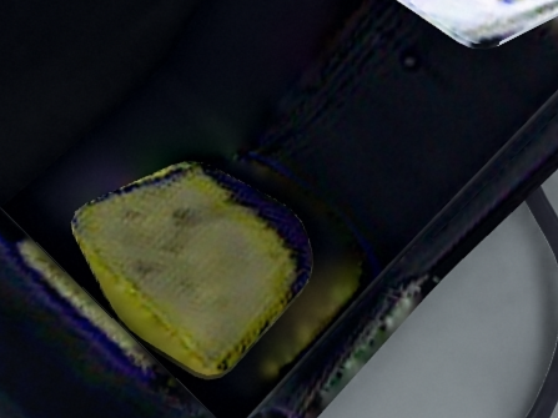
From the lens, the point at [135, 396] is about 120 mm away.
Measured from the camera, the point at [291, 238] is 134 mm away.
Measured from the camera, the tip cleaning sponge at [185, 268] is 130 mm away.
The straight-line distance between the tip cleaning sponge at [185, 268] and the point at [265, 369] is 22 mm.
